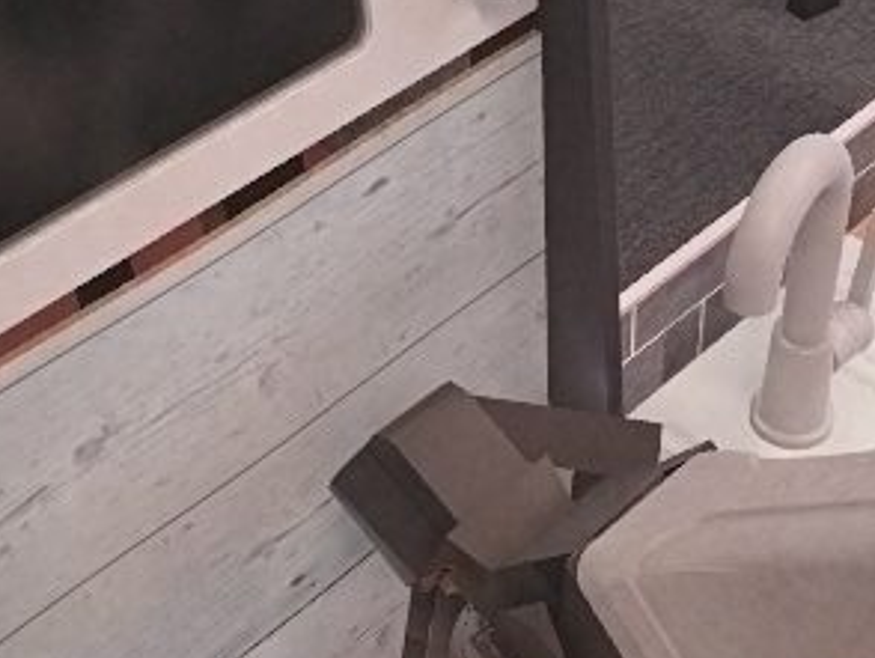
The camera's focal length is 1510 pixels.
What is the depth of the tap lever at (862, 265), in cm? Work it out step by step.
Real size: about 7.0 cm
Endpoints: (851, 335), (870, 217)
Size in pixels = sqrt((870 - 851)^2 + (335 - 217)^2) = 120 px
Distance = focal length * real size / size in pixels = 1510 * 7.0 / 120 = 88.1 cm
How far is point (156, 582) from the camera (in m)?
0.58
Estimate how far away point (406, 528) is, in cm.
53.3
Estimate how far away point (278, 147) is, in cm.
51.6
